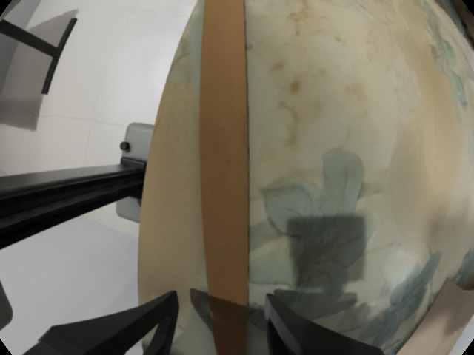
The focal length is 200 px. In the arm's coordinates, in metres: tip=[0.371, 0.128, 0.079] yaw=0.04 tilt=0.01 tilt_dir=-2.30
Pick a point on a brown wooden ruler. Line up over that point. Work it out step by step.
Brown wooden ruler: at (219, 29)
Where the gripper would land: (222, 291)
Offset right in the image ≈ -0.002 m
Offset up in the image ≈ 0.156 m
Image right, in the arm's axes = (cos(yaw), sin(yaw)) = (cos(0.04), sin(0.04)) = (0.999, 0.040)
Image up, in the arm's axes = (-sin(yaw), cos(yaw)) = (-0.040, 0.999)
Move = offset right × image right + offset up × image up = -0.002 × (0.999, 0.040) + 0.156 × (-0.040, 0.999) = (-0.008, 0.156) m
Target = tip + move = (0.371, 0.128) + (-0.008, 0.156) = (0.363, 0.284) m
Length of the move = √((-0.008)² + 0.156²) = 0.156 m
Lined up before moving (within 0.02 m)? 0.156 ≥ 0.02, so no
